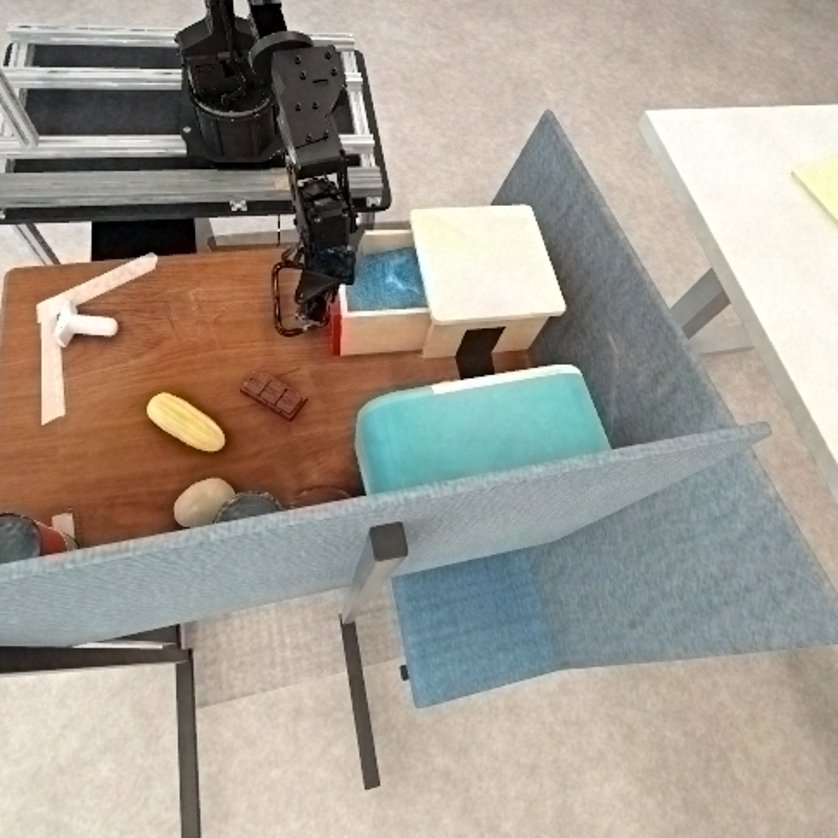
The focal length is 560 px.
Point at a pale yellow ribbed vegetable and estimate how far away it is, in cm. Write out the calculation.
Pixel: (189, 431)
Edge pixels: (150, 401), (224, 445)
Span in the image = sqrt((224 - 150)^2 + (445 - 401)^2) = 86 px
True span: about 8.6 cm
Depth = focal length * true span / span in the image = 560 * 8.6 / 86 = 56.0 cm
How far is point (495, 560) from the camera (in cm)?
76.9
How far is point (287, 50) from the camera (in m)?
0.399
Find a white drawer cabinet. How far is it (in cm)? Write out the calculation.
Pixel: (484, 246)
Edge pixels: (481, 207), (496, 352)
Span in the image = sqrt((496 - 481)^2 + (352 - 207)^2) = 146 px
True span: about 17.0 cm
Depth = focal length * true span / span in the image = 560 * 17.0 / 146 = 65.2 cm
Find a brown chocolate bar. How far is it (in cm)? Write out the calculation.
Pixel: (291, 399)
Edge pixels: (248, 380), (300, 411)
Span in the image = sqrt((300 - 248)^2 + (411 - 380)^2) = 61 px
True span: about 6.6 cm
Depth = focal length * true span / span in the image = 560 * 6.6 / 61 = 60.6 cm
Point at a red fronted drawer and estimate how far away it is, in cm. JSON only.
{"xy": [367, 329], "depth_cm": 61.1}
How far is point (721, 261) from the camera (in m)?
0.756
